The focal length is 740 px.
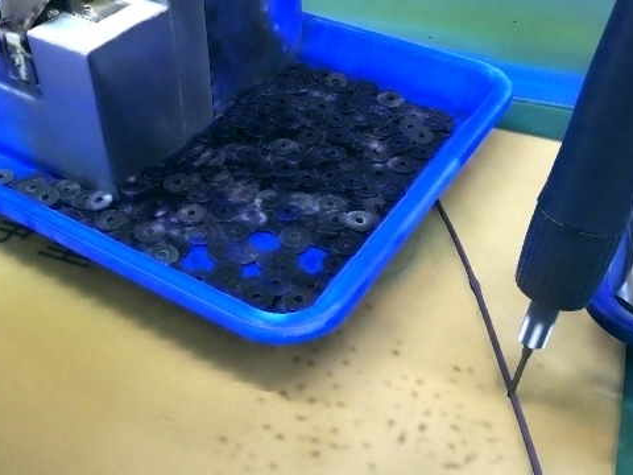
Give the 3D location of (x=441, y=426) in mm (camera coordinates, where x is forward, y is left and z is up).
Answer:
(294, -49, -74)

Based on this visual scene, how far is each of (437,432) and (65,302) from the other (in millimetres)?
175

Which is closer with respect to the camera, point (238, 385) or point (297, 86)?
point (238, 385)

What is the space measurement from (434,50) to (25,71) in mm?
236

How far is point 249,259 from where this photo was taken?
0.354 m

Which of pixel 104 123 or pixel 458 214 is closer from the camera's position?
pixel 104 123

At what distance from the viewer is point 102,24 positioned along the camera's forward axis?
348 mm

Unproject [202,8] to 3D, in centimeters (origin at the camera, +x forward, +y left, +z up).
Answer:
(38.5, 5.9, 11.9)

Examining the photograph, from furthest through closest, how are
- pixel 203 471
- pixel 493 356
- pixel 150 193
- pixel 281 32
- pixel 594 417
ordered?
pixel 281 32 → pixel 150 193 → pixel 493 356 → pixel 594 417 → pixel 203 471

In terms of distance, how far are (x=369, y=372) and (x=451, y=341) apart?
0.041 meters

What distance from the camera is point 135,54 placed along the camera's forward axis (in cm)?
35.3

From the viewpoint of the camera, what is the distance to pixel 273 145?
1.334 feet

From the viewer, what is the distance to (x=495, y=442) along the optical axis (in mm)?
289

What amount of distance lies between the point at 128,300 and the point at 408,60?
0.756 ft

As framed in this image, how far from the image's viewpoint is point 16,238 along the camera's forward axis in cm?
37.1

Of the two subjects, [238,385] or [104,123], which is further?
[104,123]

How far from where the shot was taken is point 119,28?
34.5cm

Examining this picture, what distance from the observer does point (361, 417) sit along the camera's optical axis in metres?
0.297

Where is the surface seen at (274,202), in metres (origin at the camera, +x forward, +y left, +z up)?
(0.381, 0.021, 0.018)

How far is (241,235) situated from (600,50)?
0.621 ft

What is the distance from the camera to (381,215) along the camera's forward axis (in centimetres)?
37.5

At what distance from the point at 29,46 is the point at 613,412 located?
30.8 cm

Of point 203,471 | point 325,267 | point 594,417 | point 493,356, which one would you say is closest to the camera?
point 203,471
